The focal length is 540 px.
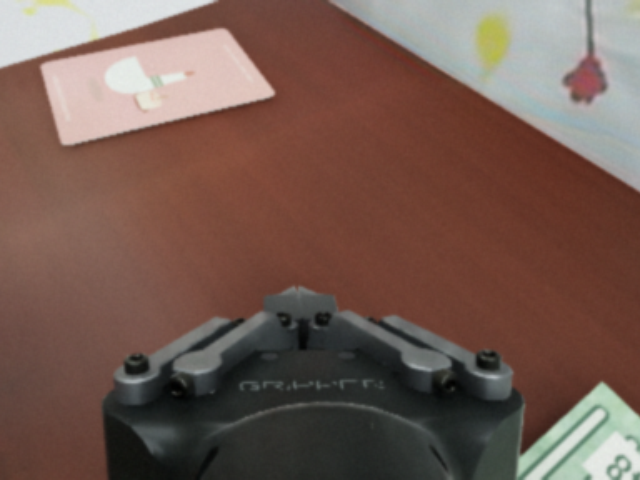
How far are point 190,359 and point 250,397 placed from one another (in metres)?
0.016

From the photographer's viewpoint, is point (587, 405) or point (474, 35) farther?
point (474, 35)

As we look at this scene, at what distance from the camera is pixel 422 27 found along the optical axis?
0.387m

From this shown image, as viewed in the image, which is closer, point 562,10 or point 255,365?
point 255,365

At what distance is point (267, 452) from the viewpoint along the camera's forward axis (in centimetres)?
8.2

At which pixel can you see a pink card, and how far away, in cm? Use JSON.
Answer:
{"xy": [125, 79], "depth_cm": 35.0}

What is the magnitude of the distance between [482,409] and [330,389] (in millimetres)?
32

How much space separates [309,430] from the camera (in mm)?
84

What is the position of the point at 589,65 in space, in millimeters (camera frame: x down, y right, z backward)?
(-93, 143, -299)

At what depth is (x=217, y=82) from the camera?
0.352m

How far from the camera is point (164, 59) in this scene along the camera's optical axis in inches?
14.52

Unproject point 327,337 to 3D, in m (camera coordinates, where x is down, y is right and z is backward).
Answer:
(0.028, 0.002, -0.158)

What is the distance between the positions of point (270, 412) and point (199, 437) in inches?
0.78

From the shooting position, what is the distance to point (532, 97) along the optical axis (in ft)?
1.123

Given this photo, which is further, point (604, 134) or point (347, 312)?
point (604, 134)

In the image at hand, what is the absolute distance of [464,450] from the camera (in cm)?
10.8

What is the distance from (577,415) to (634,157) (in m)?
0.180

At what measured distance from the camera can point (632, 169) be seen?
1.022 feet
